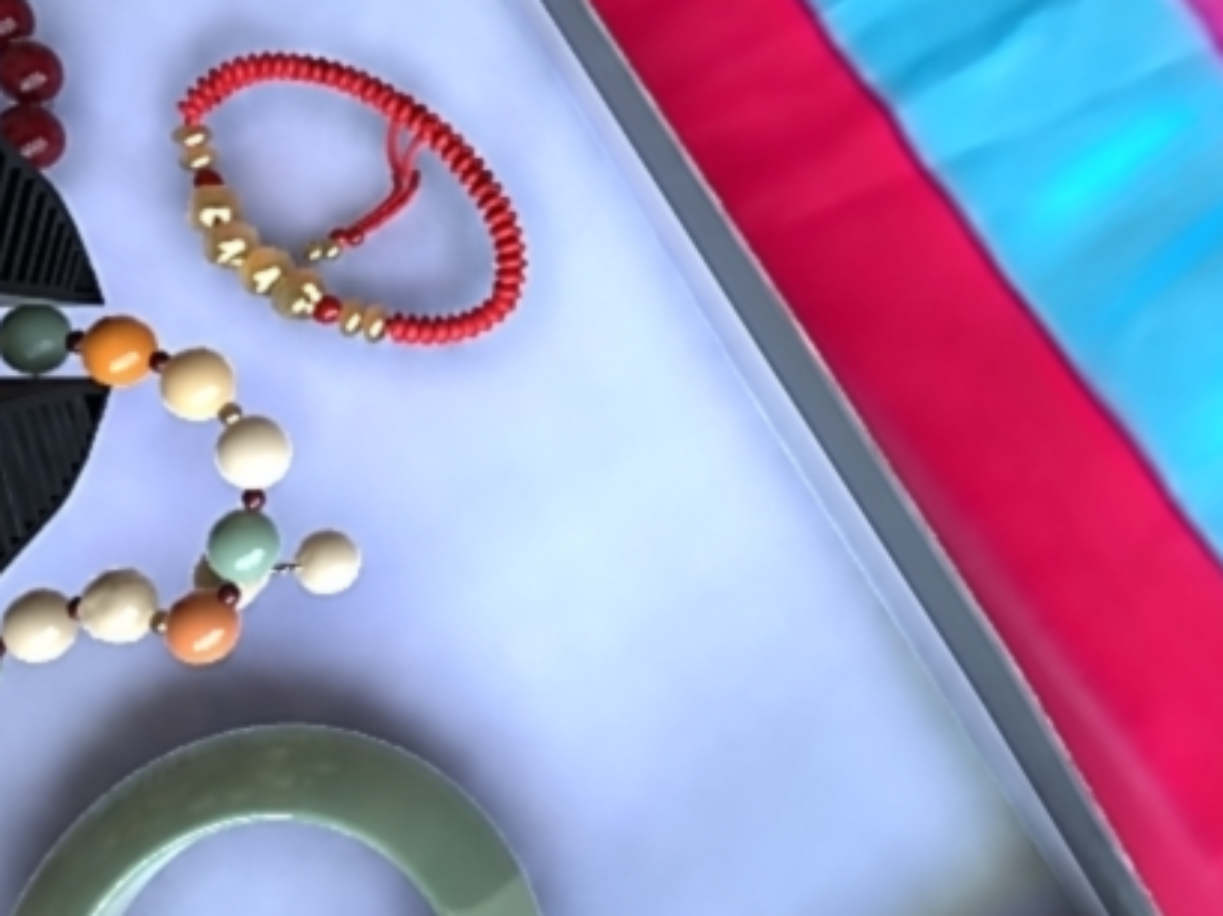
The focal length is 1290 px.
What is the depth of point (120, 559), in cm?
21.8
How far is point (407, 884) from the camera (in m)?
0.208
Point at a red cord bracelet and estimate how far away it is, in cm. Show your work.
Position in the image: (299, 284)
Endpoints: (315, 318), (382, 84)
Apparent size = sqrt((382 - 315)^2 + (318 - 84)^2) = 243 px
Real size: about 4.2 cm
Depth = focal length * real size / apparent size = 1290 * 4.2 / 243 = 22.3 cm
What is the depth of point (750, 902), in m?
0.212
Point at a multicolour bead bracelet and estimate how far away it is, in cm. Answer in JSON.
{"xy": [219, 571], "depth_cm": 16.8}
